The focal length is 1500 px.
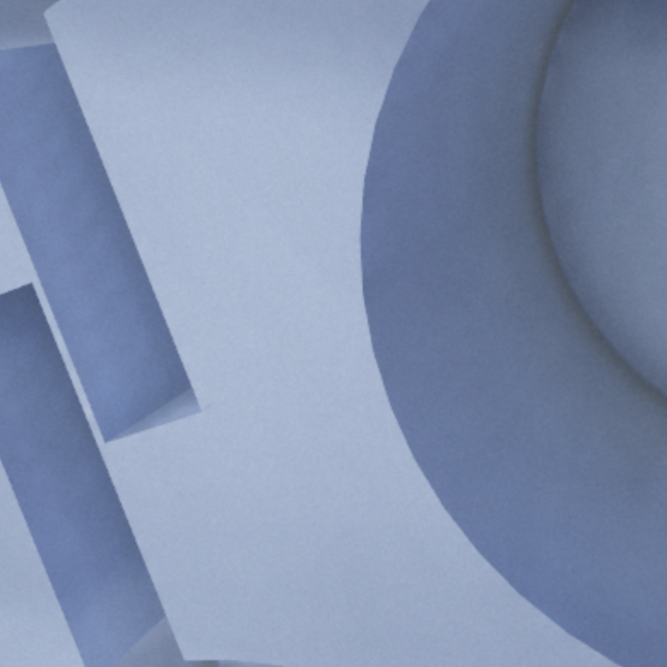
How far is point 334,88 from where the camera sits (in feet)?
0.30

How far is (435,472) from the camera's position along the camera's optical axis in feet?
0.32

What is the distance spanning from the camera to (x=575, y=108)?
13.7 cm

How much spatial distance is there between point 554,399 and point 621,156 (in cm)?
2.8

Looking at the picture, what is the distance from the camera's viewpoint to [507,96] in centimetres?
12.4

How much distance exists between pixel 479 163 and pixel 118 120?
0.03 meters

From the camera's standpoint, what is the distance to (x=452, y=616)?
98 millimetres

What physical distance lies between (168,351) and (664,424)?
0.05m

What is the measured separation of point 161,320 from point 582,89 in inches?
1.85

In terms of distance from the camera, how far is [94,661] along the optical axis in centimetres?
11.0

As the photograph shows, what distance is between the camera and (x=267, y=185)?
0.311 ft

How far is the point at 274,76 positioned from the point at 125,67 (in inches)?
0.41

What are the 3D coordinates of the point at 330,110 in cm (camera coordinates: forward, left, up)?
(9.2, 0.0, 1.4)

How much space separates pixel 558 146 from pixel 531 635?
2.23 inches

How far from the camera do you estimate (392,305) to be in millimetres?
99

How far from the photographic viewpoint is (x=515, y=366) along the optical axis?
119 mm

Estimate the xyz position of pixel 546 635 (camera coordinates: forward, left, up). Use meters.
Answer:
(0.096, -0.013, -0.019)

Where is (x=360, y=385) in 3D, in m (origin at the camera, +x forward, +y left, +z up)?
(0.096, -0.002, -0.003)
